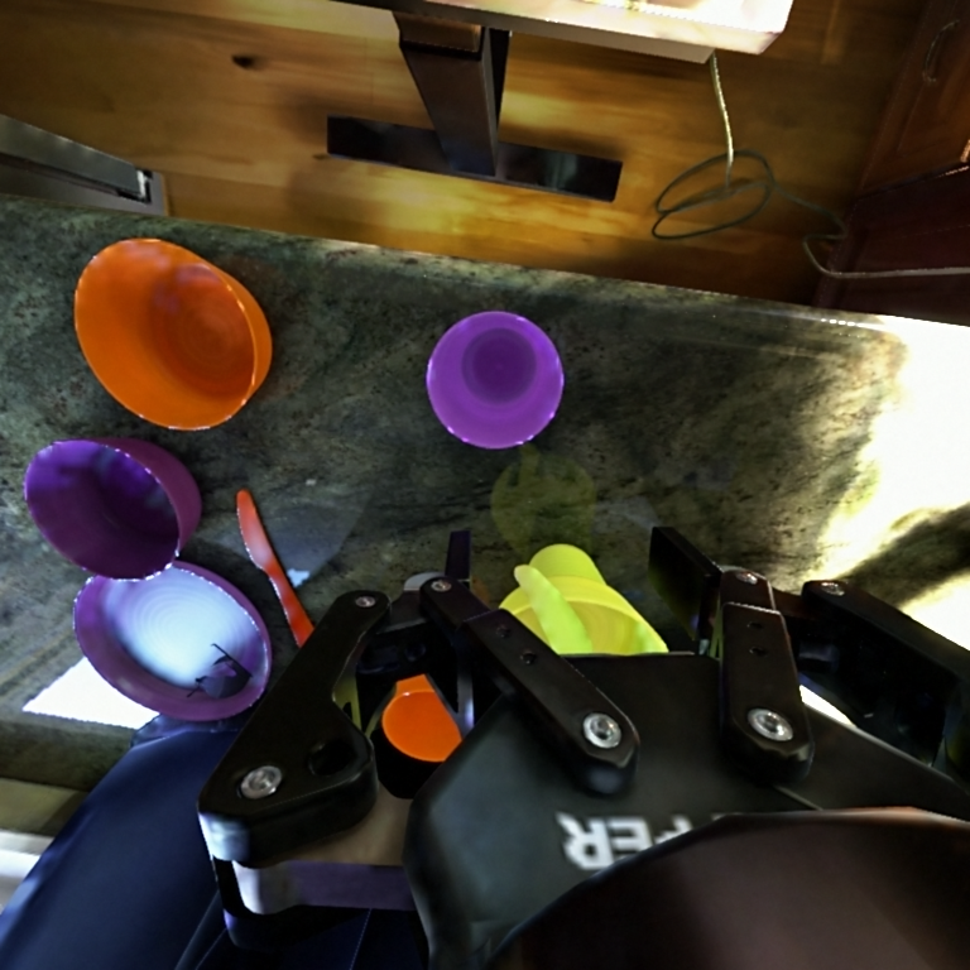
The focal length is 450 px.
Input: Along the gripper's forward direction, how far do the fingertips have left to the yellow utensil?
Output: Around 62 mm
Input: Where's the purple bowl @ <131, 493> relative to the claw, left or right?
Output: Left
Input: What planar nudge makes the fingers point straight at the purple plate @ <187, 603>?
Output: 302 mm left and 159 mm down
Input: Relative to my fingertips, how far to the side is the red knife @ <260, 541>?
Output: 217 mm left
Input: Compared with the jaws, is the yellow utensil on the left or the right?
Output: Right
